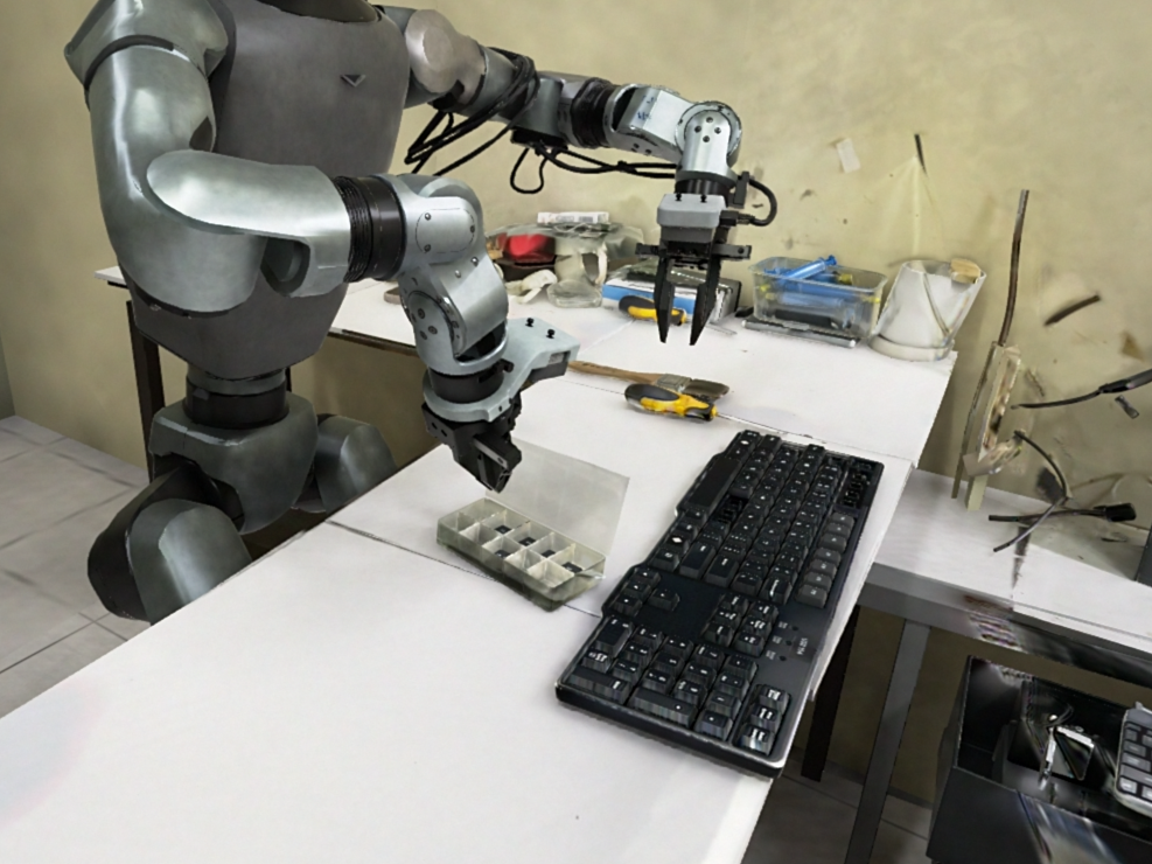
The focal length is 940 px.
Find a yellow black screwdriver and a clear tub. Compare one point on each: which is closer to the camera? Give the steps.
Yellow black screwdriver: at (660, 398), depth ≈ 97.2 cm
Clear tub: at (852, 305), depth ≈ 116.6 cm
Comparison: 97.2 < 116.6
Answer: yellow black screwdriver
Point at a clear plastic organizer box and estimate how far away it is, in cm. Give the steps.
Position in the image: (598, 492)
Edges: (500, 582), (577, 459)
Size in pixels = √((577 − 500)² + (582 − 459)²) = 145 px
Real size ≈ 10.7 cm
Depth = focal length × real size ÷ size in pixels = 940 × 10.7 ÷ 145 = 69.4 cm
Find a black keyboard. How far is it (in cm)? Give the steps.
Position in the image: (686, 656)
Edges: (645, 558), (832, 622)
Size in pixels = √((832 − 645)² + (622 − 558)²) = 198 px
Real size ≈ 13.4 cm
Depth = focal length × real size ÷ size in pixels = 940 × 13.4 ÷ 198 = 63.6 cm
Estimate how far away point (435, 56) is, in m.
0.788
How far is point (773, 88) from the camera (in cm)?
123.4
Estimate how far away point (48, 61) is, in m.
2.084
